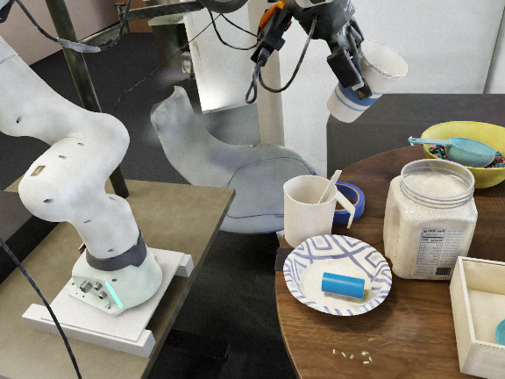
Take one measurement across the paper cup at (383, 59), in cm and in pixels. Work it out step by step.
Real size ≈ 8.4 cm
Endpoints: (360, 43), (405, 74)
Apparent size = √((405 - 360)² + (74 - 43)²) = 55 px
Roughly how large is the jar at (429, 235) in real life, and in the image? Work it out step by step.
Real size ≈ 17.1 cm
Endpoints: (428, 278), (432, 158)
Apparent size = √((432 - 428)² + (278 - 158)²) = 120 px
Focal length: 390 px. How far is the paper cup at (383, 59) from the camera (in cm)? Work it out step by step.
Distance = focal length × real size / apparent size = 390 × 8.4 / 55 = 59.6 cm
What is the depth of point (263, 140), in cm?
239.0
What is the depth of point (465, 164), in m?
0.712
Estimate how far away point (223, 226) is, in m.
1.706
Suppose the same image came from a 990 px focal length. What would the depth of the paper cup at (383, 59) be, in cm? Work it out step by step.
Distance = focal length × real size / apparent size = 990 × 8.4 / 55 = 151.2 cm
